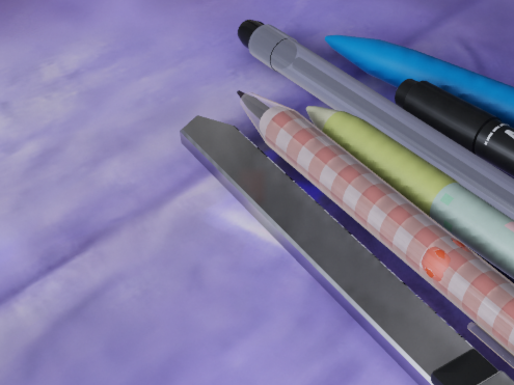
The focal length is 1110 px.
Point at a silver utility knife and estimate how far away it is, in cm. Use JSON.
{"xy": [274, 193], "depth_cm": 23.4}
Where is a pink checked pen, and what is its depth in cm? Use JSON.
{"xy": [505, 317], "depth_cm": 20.0}
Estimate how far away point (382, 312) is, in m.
0.206
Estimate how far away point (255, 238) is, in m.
0.230
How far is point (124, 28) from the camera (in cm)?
29.6
